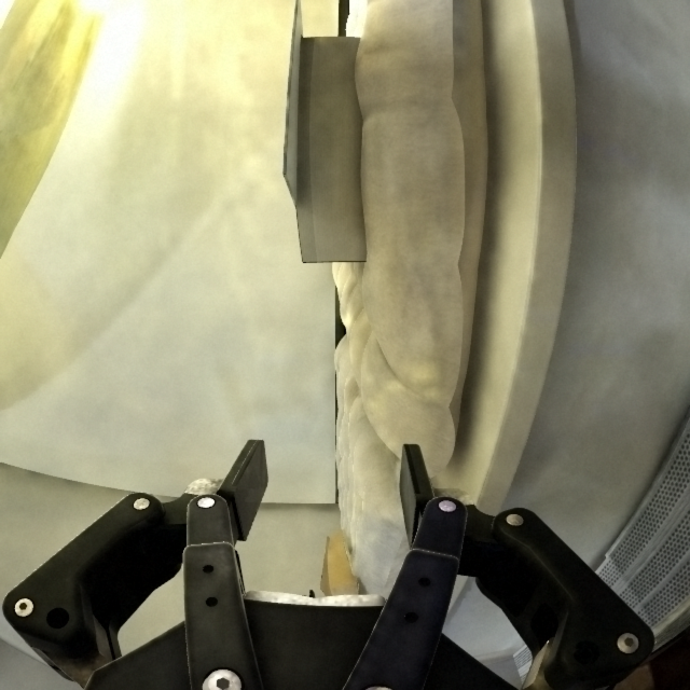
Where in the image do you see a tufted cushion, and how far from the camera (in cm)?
(415,70), 12.4 cm

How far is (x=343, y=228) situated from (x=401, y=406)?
0.112 m

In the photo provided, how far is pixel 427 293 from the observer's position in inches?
6.71

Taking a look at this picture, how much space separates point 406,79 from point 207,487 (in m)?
0.186

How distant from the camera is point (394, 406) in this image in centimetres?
21.6

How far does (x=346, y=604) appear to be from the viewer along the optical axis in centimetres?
5.9

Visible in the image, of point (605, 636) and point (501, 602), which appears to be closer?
point (605, 636)

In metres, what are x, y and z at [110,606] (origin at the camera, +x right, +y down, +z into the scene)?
(-0.063, 0.070, 0.060)

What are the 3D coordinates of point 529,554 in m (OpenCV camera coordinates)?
(0.044, 0.050, 0.065)

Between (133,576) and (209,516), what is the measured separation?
3.7 cm

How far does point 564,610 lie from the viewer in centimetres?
4.9

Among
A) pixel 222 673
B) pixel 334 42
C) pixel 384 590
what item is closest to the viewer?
pixel 222 673

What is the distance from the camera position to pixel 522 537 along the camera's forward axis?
2.78 inches

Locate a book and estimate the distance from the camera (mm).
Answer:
(336, 135), 169 mm

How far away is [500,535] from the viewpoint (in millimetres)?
75

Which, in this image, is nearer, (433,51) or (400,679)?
(400,679)

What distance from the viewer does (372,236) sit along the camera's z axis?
180 mm

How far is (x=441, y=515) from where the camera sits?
8.2cm

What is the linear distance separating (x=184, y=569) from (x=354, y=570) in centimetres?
35.2
